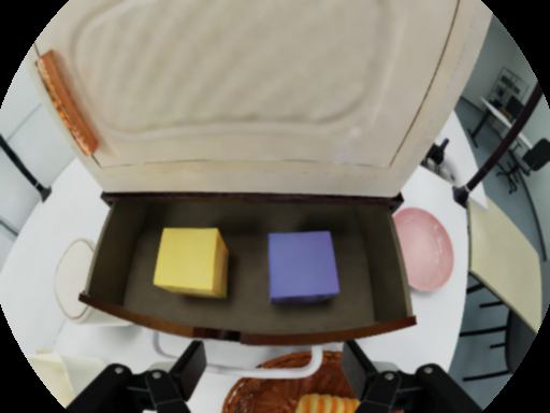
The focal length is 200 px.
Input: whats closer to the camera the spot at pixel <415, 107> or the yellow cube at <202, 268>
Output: the spot at pixel <415, 107>
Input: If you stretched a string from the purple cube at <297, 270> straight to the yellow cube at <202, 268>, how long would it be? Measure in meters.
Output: I'd say 0.083 m.
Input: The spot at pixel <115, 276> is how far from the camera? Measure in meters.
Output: Roughly 0.183 m from the viewpoint.
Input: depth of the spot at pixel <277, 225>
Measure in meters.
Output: Roughly 0.260 m.
